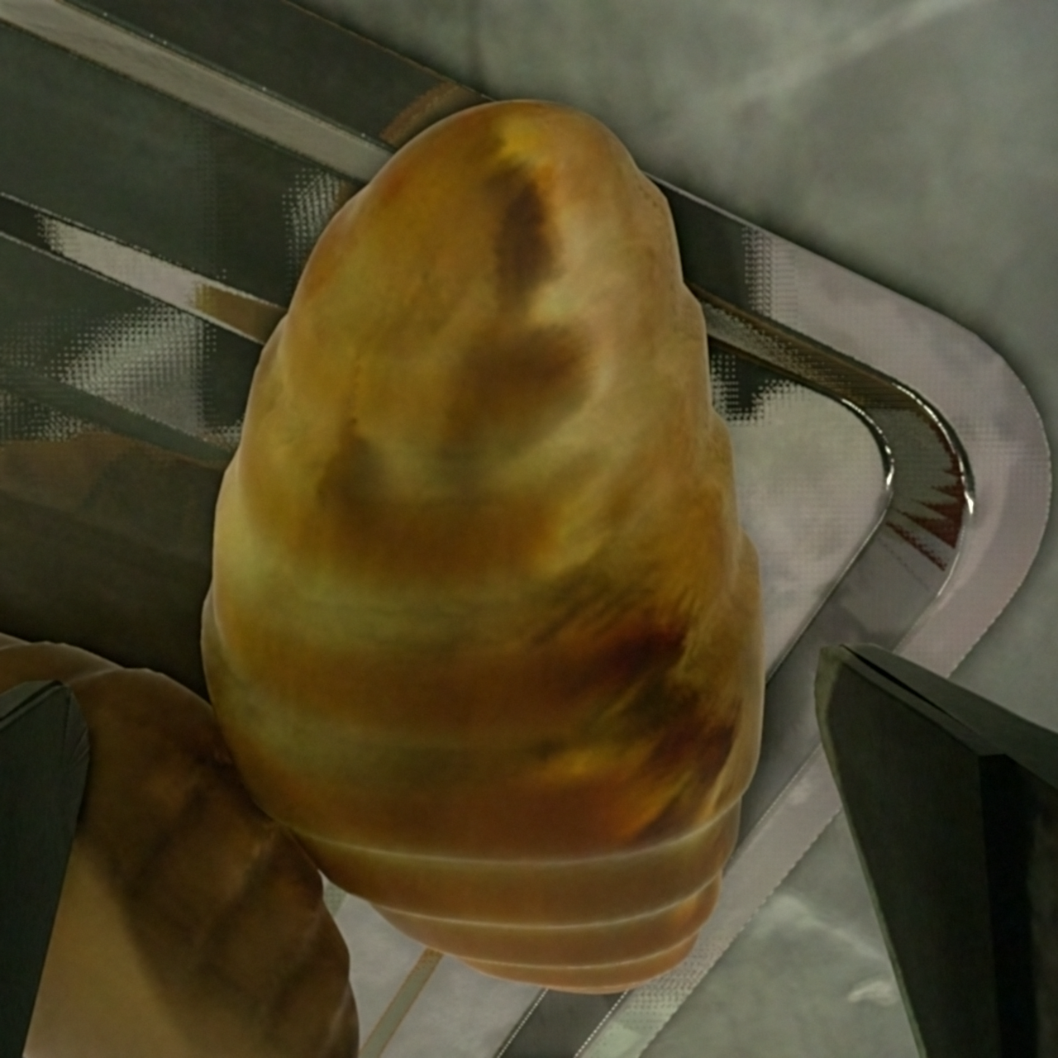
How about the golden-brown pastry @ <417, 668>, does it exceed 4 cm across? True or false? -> True
